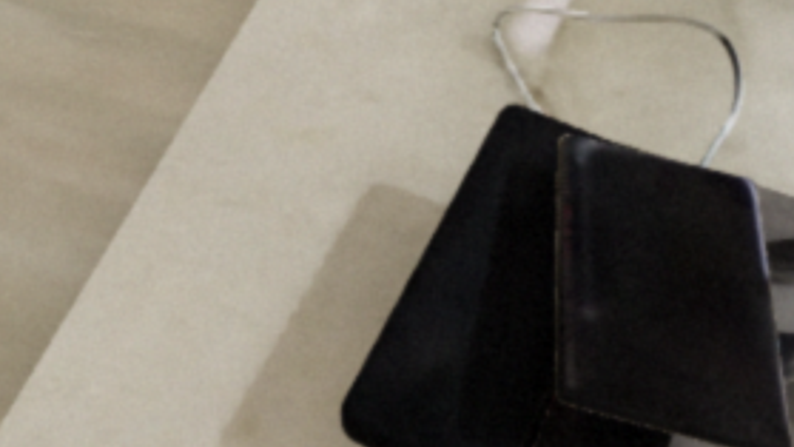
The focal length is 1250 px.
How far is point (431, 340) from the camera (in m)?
0.538
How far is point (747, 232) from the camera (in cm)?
52.7
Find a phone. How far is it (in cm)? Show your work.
Location: (684, 274)
Edges: (555, 297), (771, 297)
Size in the image = 771 - 555 = 216 px
Physical size ≈ 8.9 cm
Depth = focal length * physical size / size in the image = 1250 * 8.9 / 216 = 51.5 cm
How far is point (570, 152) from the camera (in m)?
0.550
